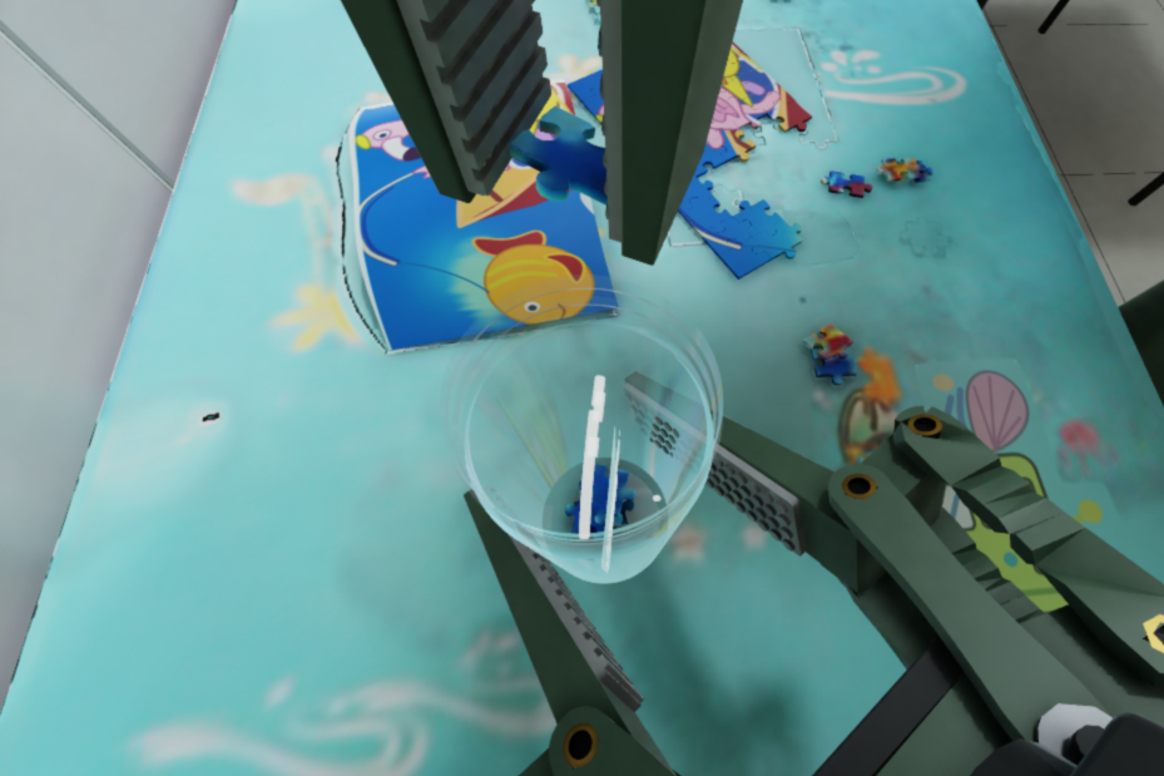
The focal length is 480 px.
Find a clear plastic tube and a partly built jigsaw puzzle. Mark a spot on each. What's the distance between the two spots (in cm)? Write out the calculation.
Clear plastic tube: at (508, 391), depth ≈ 10.8 cm
Partly built jigsaw puzzle: at (739, 90), depth ≈ 26.7 cm
Difference across the image ≈ 20.0 cm
Depth difference = 26.7 - 10.8 = 15.9 cm
Distance = sqrt(difference across the image^2 + depth difference^2) = sqrt(20.0^2 + 15.9^2) = 25.6 cm
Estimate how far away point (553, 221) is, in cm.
21.4
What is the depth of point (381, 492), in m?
0.188
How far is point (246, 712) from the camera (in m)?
0.162
